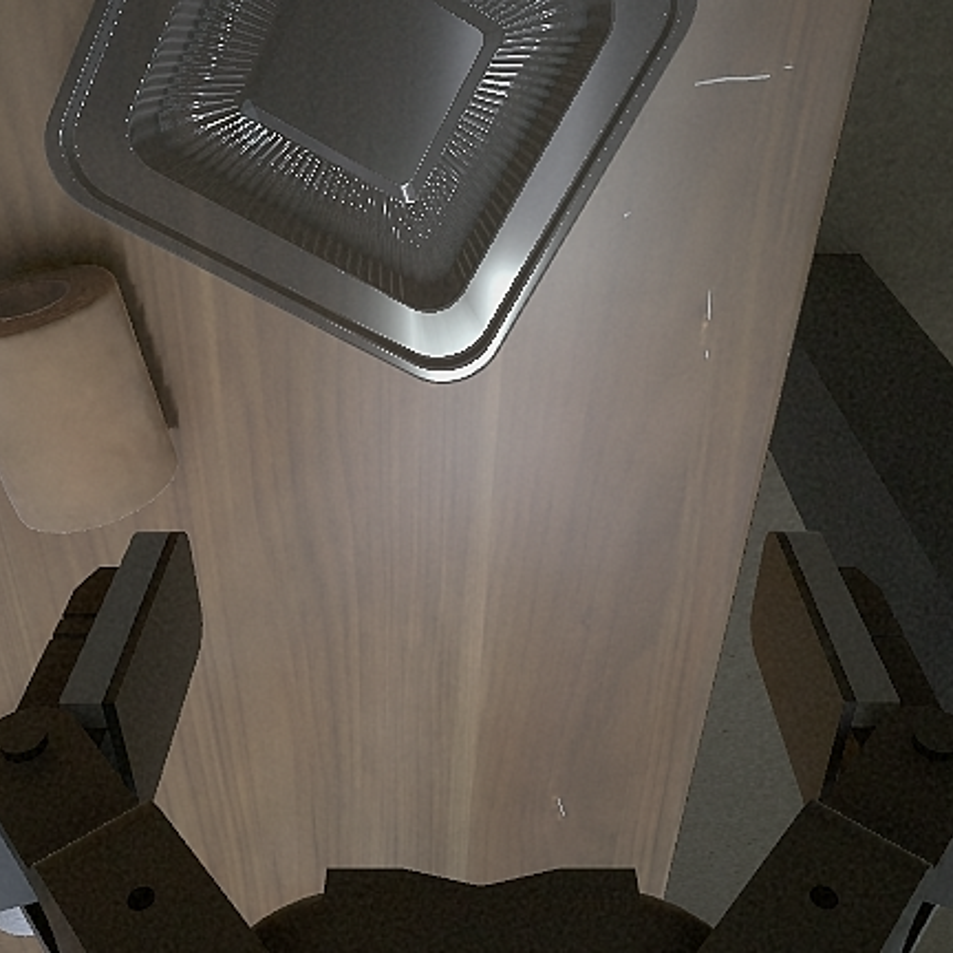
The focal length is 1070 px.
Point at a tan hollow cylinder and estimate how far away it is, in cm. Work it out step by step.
Pixel: (45, 407)
Endpoints: (13, 276), (106, 524)
Apparent size = √((106 − 13)² + (524 − 276)²) = 265 px
True size ≈ 9.2 cm
Depth = focal length × true size ÷ apparent size = 1070 × 9.2 ÷ 265 = 37.1 cm
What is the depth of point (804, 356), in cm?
107.0
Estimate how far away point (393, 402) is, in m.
0.413
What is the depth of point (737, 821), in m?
1.873
